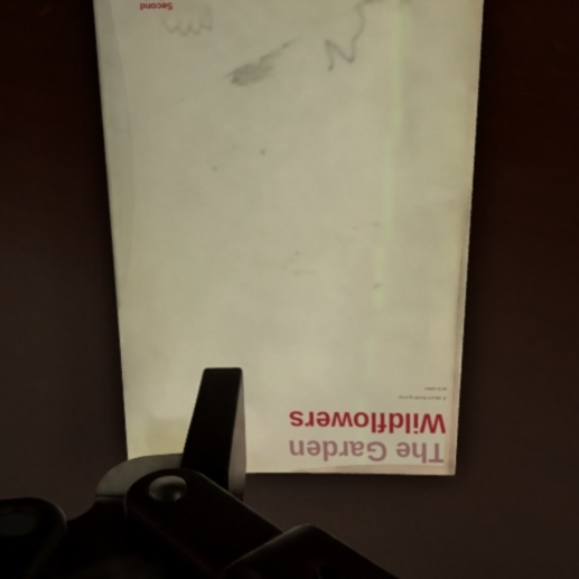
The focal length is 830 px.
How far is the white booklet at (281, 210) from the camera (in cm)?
28.3
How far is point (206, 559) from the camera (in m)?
0.095
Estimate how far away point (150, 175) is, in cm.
28.2
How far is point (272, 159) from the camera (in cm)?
27.9
